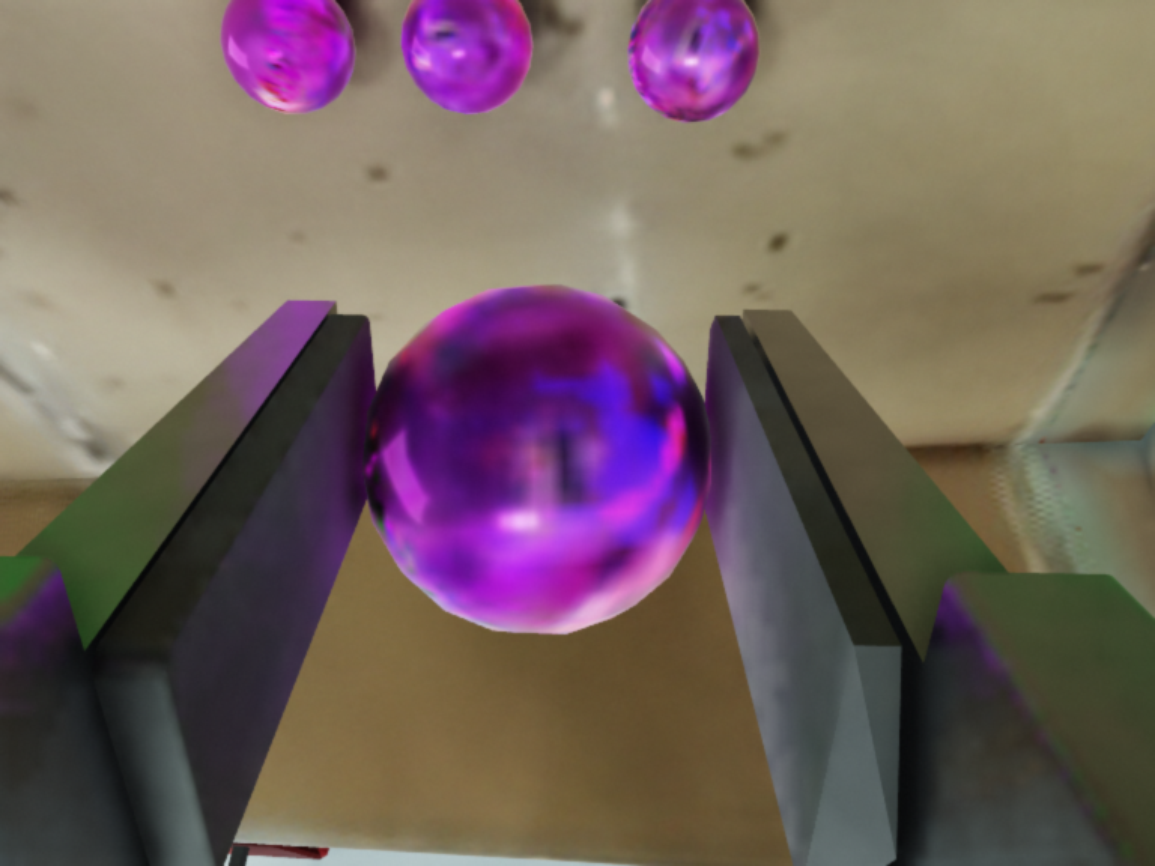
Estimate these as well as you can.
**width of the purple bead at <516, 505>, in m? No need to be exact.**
~0.03 m

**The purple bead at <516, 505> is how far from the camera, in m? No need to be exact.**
~0.06 m

